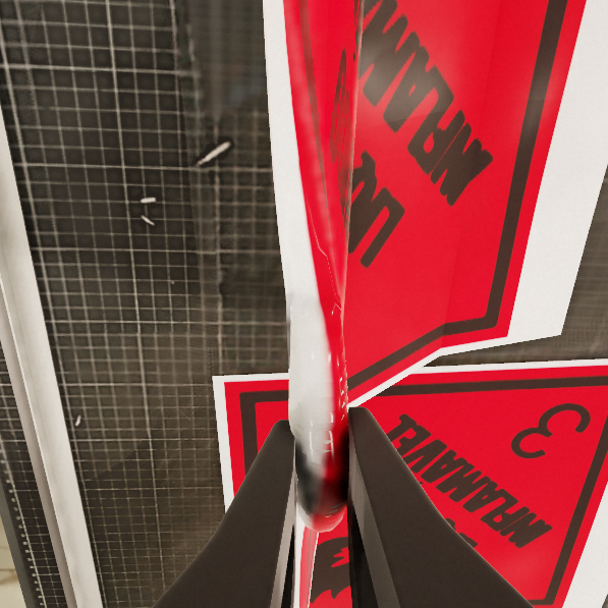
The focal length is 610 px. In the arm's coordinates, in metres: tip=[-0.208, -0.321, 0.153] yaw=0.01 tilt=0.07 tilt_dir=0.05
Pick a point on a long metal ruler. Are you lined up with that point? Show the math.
Long metal ruler: pixel (22, 306)
Going straight down, the gripper lands at: (279, 85)
Error right in the image ~ -0.154 m
Error up in the image ~ -0.124 m
Image right, in the arm's axes = (cos(yaw), sin(yaw)) = (cos(0.01), sin(0.01)) = (1.000, 0.010)
Image up, in the arm's axes = (-sin(yaw), cos(yaw)) = (-0.010, 1.000)
Move = error right * image right + error up * image up = -0.154 * (1.000, 0.010) + (-0.124) * (-0.010, 1.000) = (-0.153, -0.126) m
Target = tip + move = (-0.208, -0.321) + (-0.153, -0.126) = (-0.361, -0.447) m
Length of the move = sqrt((-0.153)**2 + (-0.126)**2) = 0.198 m
Lined up (within 0.02 m)? 0.198 >= 0.02, so no
